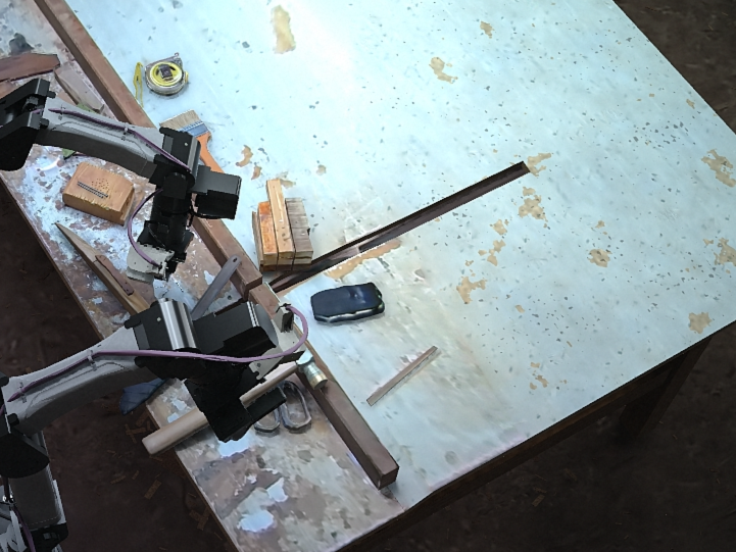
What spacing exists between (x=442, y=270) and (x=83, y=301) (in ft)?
1.973

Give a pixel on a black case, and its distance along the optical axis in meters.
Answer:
(329, 306), 2.550 meters

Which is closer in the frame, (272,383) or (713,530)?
(272,383)

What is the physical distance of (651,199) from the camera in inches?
109.88

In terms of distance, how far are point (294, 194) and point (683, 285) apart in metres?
0.687

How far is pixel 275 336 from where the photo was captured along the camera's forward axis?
1.927 meters

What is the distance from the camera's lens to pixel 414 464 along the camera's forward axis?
243.8 centimetres

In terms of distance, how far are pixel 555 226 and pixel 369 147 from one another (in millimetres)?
356

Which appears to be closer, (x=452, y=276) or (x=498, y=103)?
(x=452, y=276)

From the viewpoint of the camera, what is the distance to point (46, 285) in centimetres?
340.7

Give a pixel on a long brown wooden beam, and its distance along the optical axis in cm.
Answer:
(108,90), 269.9 cm

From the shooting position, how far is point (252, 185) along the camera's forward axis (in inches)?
105.81

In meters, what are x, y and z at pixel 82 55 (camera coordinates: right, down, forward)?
(-0.503, -0.388, 2.742)

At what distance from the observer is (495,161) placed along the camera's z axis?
2789 mm

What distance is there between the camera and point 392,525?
288.8 centimetres

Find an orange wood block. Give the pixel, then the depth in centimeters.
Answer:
(120,201), 258.2 centimeters

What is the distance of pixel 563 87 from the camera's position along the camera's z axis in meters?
2.908

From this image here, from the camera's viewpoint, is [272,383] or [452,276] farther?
[452,276]

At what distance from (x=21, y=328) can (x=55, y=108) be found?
3.928 feet

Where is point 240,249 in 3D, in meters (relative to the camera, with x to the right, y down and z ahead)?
(-0.209, -0.043, 2.555)
